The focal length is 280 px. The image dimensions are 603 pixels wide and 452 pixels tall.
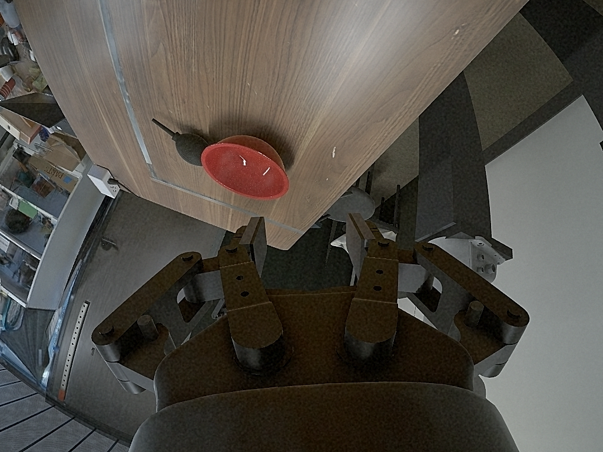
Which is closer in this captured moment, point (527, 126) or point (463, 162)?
point (463, 162)

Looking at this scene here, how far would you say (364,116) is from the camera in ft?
1.145

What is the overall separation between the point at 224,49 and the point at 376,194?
73.90 inches

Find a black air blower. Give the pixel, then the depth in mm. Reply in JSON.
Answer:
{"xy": [187, 142], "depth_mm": 448}

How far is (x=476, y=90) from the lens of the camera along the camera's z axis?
100.2cm

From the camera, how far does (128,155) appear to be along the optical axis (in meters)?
0.612

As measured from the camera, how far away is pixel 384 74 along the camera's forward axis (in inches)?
11.00

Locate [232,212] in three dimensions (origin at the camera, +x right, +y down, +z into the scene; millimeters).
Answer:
(-201, -39, 783)

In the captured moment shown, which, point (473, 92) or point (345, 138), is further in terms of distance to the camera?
point (473, 92)

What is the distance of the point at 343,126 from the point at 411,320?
1.158ft

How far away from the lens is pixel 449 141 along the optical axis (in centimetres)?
61.6

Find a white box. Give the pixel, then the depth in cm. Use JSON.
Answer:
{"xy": [103, 178], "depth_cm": 71.4}

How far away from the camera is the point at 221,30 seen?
267 mm

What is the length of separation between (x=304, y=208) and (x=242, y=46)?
1.344ft

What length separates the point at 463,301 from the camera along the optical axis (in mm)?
79

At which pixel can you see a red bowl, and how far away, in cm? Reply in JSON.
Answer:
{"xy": [244, 155], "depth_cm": 50.1}

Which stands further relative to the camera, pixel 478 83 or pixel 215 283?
pixel 478 83

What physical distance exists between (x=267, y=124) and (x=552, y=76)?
4.339ft

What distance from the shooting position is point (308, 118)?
1.252ft

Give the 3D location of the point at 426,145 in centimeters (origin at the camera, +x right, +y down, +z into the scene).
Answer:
(36.8, -23.8, 72.9)
